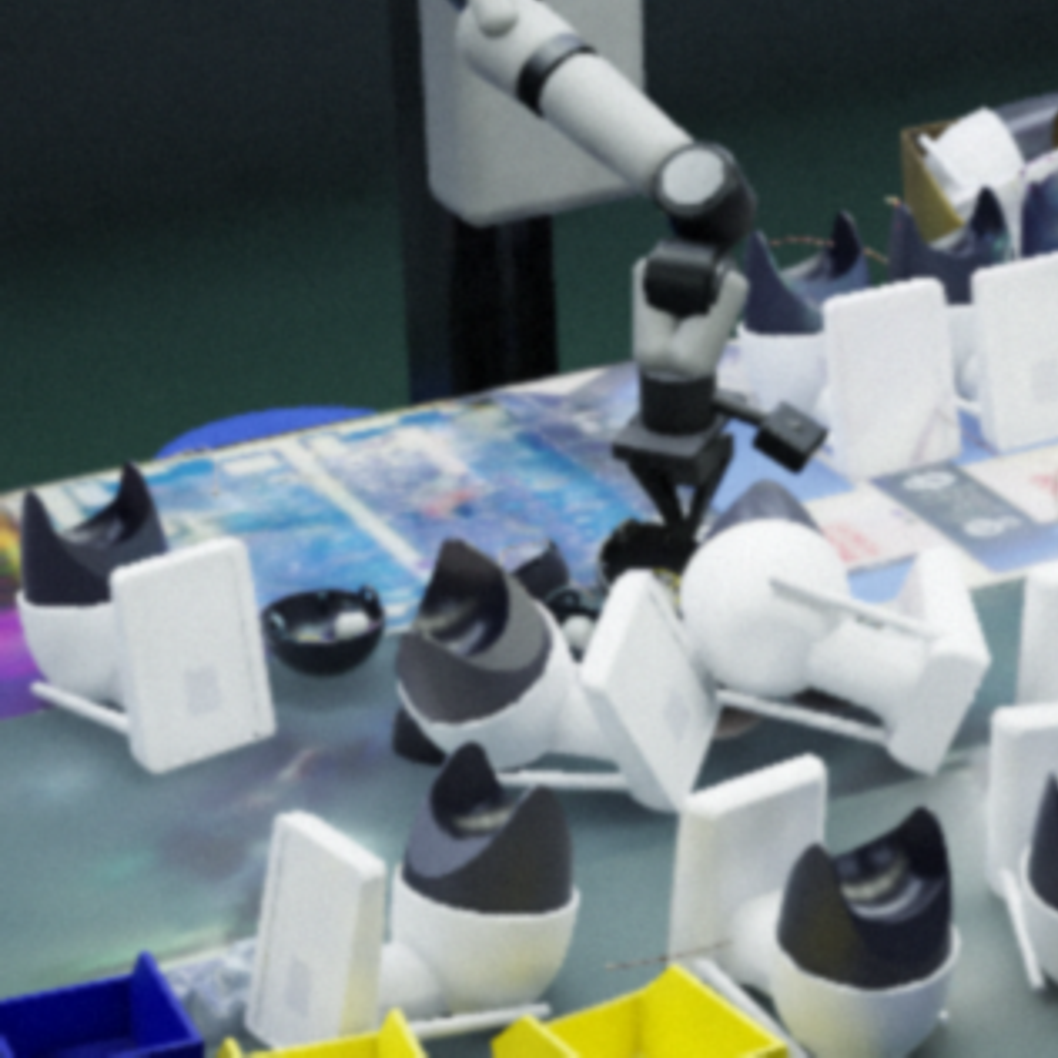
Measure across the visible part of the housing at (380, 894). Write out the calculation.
Actual size ≈ 19.2 cm
Endpoints: (261, 903), (572, 881)
Size in the image = √((572 - 261)² + (903 - 881)²) = 312 px
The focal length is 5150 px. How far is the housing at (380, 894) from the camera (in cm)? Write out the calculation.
Distance from the camera = focal length × actual size / size in the image = 5150 × 19.2 / 312 = 316.9 cm
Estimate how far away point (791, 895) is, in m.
3.12
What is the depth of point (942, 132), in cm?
508.7
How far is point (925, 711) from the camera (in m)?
3.49
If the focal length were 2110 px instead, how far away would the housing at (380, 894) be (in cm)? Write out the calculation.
Distance from the camera = focal length × actual size / size in the image = 2110 × 19.2 / 312 = 129.8 cm
